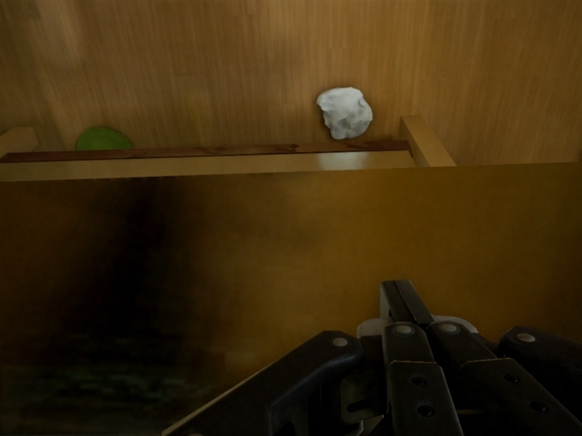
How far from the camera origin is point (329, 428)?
11.7 cm

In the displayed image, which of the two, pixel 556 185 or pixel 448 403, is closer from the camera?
pixel 448 403

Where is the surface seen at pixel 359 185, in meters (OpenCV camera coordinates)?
(0.042, -0.019, 0.265)

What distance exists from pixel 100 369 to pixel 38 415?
23mm

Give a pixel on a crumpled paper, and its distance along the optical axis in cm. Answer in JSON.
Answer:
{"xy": [345, 104], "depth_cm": 89.3}

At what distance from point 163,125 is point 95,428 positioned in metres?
0.908

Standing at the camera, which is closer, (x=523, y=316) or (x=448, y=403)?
(x=448, y=403)

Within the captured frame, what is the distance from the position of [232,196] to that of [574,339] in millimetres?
182

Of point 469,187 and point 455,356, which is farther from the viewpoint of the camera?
point 469,187

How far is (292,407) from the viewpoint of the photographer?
98mm

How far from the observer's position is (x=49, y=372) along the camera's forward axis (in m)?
0.160

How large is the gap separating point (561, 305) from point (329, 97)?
30.88 inches

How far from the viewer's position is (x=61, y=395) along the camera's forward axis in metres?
0.152

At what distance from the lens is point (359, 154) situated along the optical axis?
81.6 cm

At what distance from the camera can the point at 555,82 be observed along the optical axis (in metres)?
0.904

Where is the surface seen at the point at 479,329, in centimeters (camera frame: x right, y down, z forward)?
(7.2, 4.3, 16.7)

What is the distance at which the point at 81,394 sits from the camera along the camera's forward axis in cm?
15.2

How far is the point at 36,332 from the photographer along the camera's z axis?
17.7 cm
